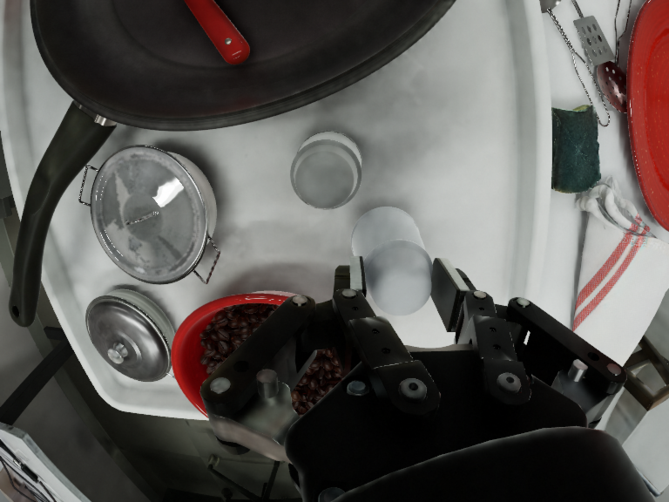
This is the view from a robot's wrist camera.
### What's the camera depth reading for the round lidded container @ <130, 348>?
approx. 0.245 m

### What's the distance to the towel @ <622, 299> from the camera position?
approx. 0.222 m

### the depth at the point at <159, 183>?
approx. 0.193 m

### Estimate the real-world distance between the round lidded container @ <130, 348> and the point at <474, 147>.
approx. 0.323 m

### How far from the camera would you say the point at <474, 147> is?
approx. 0.216 m

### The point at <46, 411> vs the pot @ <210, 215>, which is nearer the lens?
the pot @ <210, 215>

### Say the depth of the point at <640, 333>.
approx. 0.231 m

